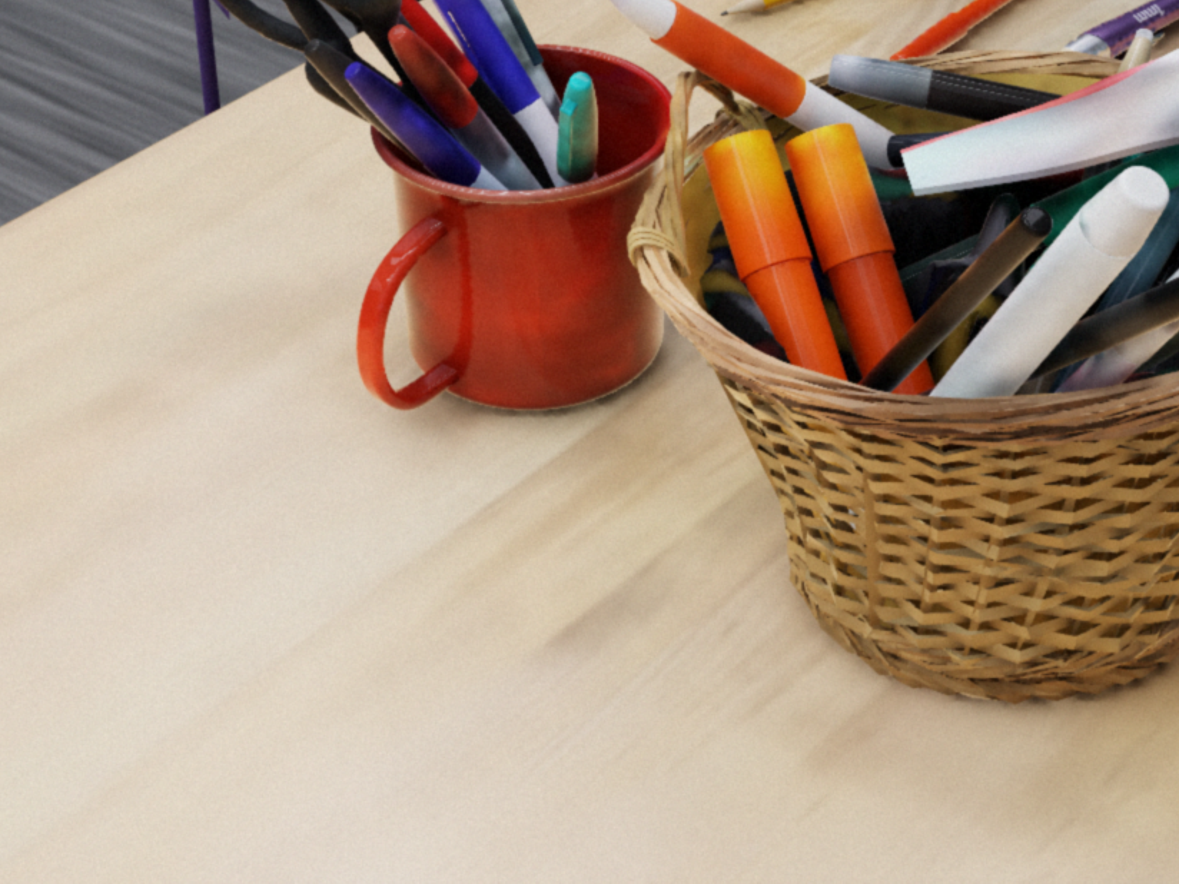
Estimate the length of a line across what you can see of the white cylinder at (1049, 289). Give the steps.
Real size ≈ 1.5 cm
Opposite edges: (1028, 272), (1081, 316)
Apparent size = √((1081 − 1028)² + (316 − 272)²) = 69 px
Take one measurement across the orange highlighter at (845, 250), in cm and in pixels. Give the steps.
Real size ≈ 1.9 cm
Opposite edges: (818, 260), (890, 236)
Apparent size = √((890 − 818)² + (260 − 236)²) = 76 px
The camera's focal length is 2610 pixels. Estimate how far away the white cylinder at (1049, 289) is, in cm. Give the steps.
Depth = focal length × real size / apparent size = 2610 × 1.5 / 69 = 56.7 cm
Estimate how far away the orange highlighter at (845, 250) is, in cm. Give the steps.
Depth = focal length × real size / apparent size = 2610 × 1.9 / 76 = 65.2 cm
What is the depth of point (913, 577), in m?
0.655
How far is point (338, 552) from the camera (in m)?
0.738
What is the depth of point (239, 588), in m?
0.727
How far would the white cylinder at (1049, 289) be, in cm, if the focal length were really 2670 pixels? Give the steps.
Depth = focal length × real size / apparent size = 2670 × 1.5 / 69 = 58.0 cm
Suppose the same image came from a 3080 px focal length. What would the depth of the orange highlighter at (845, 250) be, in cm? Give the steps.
Depth = focal length × real size / apparent size = 3080 × 1.9 / 76 = 77.0 cm
